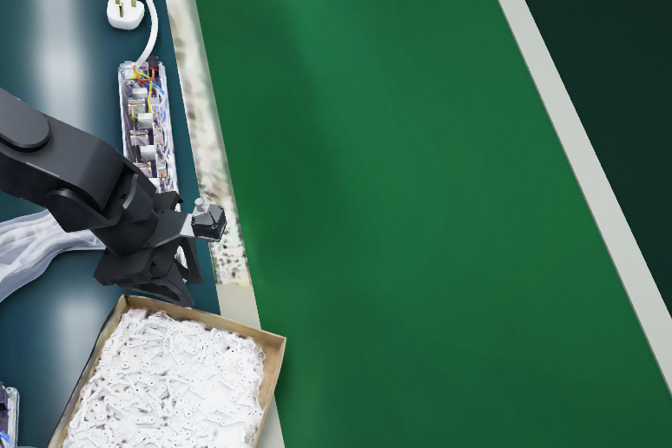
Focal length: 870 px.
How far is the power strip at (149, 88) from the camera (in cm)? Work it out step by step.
Actual size: about 6.2 cm
Endpoints: (120, 92), (167, 87)
Apparent size = sqrt((167 - 120)^2 + (92 - 87)^2) = 47 px
Depth = focal length * actual size / apparent size = 870 * 6.2 / 47 = 114.8 cm
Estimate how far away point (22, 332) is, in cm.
95.1
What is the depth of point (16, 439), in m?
0.88
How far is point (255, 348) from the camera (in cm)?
95.0
